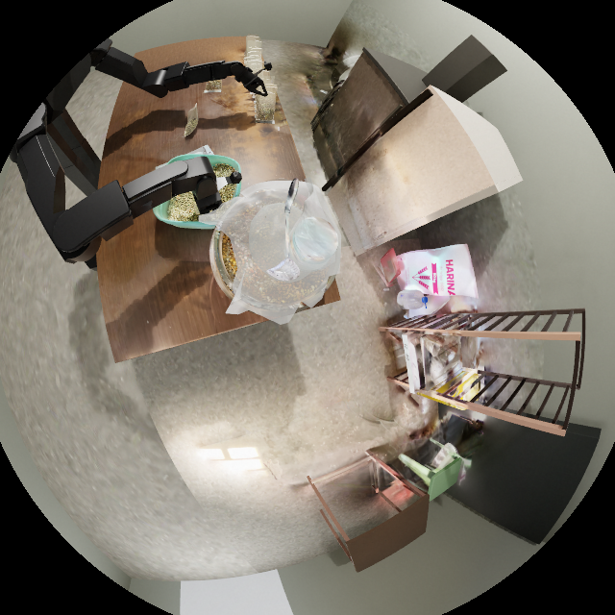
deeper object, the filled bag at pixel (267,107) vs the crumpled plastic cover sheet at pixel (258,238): filled bag
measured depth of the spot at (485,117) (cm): 86
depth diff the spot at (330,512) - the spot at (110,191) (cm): 79
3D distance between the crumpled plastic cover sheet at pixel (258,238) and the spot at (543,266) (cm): 166
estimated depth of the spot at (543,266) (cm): 90
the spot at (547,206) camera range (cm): 75
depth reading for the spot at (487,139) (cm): 64
